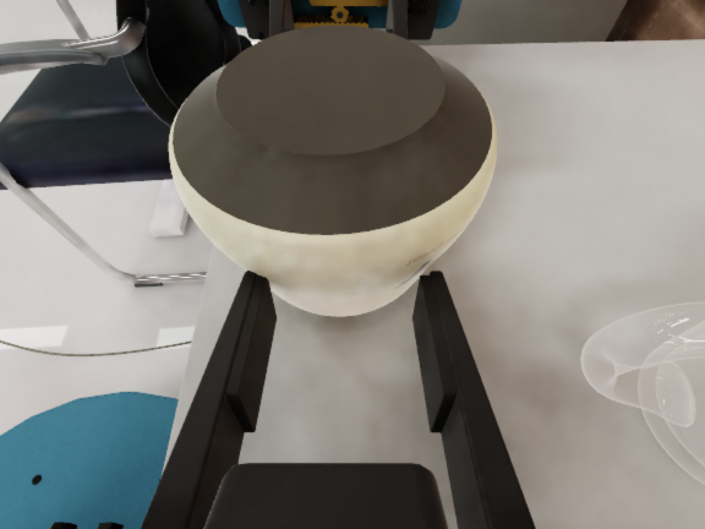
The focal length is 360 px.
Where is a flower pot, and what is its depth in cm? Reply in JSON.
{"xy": [306, 192], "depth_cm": 9.3}
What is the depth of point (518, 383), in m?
0.153
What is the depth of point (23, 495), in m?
0.513
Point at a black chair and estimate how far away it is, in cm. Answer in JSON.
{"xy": [70, 116], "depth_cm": 73.7}
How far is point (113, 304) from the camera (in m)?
1.002
